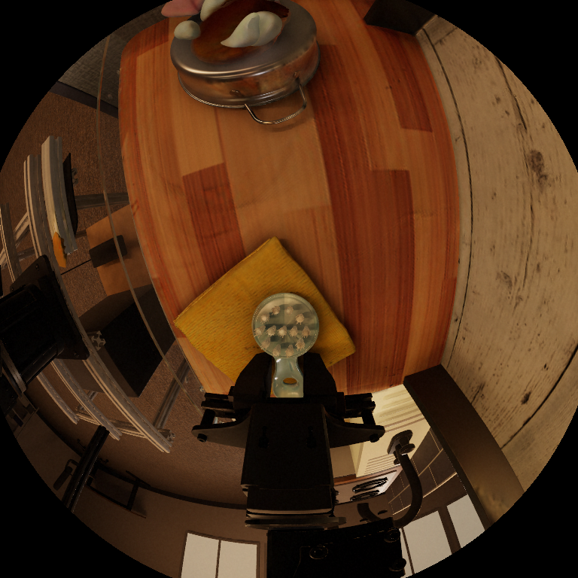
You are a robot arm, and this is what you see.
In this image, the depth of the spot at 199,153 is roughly 0.107 meters.
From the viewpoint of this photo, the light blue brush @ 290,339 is 0.126 meters away.
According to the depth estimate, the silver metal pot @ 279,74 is 0.073 meters from the camera.
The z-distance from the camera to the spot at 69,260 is 0.627 meters.
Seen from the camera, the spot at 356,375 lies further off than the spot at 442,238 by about 0.047 meters.
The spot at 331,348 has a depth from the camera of 0.150 meters.
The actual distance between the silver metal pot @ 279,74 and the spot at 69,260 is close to 1.171 meters.
